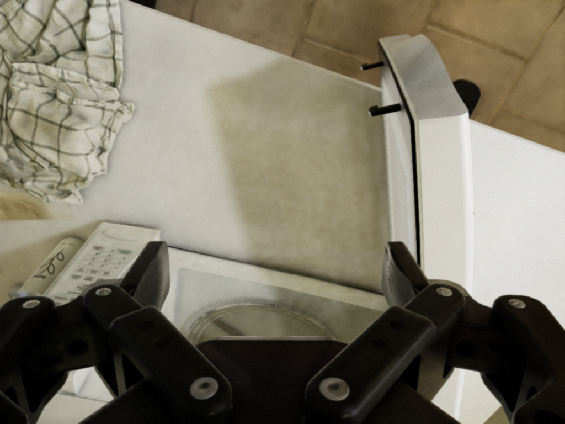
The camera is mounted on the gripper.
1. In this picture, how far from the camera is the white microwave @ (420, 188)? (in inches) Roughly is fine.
13
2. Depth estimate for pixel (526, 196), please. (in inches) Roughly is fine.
26
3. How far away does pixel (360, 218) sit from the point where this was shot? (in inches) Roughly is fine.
27
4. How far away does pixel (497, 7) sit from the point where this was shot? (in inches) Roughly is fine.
47
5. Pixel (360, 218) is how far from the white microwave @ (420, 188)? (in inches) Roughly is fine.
15
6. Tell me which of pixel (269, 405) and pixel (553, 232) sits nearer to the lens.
pixel (269, 405)
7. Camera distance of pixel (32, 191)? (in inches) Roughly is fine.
27
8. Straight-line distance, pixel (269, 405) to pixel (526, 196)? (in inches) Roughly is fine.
26
